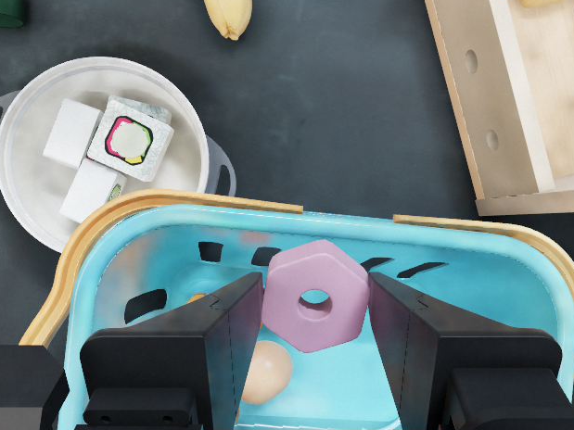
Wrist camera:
Input: How wide do my fingers need to spread to hold the white patterned block at 131,135 in centimeters?
Output: 3.9 cm.
Input: At what distance from the camera does the green toy seaweed at 6,8 appear in centimeters?
Output: 33.0 cm.
Input: Please determine how far apart the green toy seaweed at 6,8 and the white patterned block at 131,135 are. I need it in centimeters.
Output: 11.2 cm.
